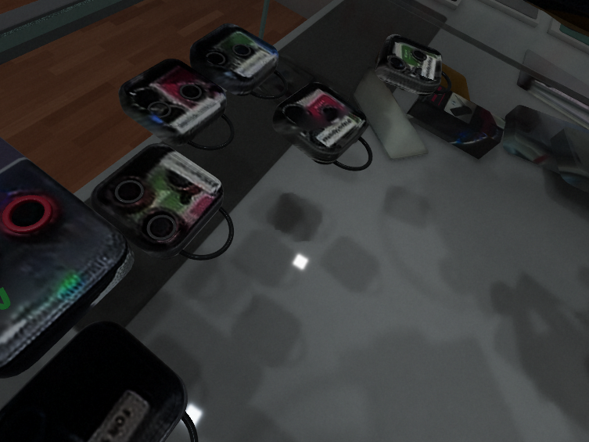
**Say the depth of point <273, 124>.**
The distance between the lens and point <273, 124> is 7.0 inches.

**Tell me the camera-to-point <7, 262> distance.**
The estimated depth of point <7, 262> from the camera is 3.7 inches.

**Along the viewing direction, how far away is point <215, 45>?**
Relative to the camera, point <215, 45> sits at a depth of 7.3 inches.

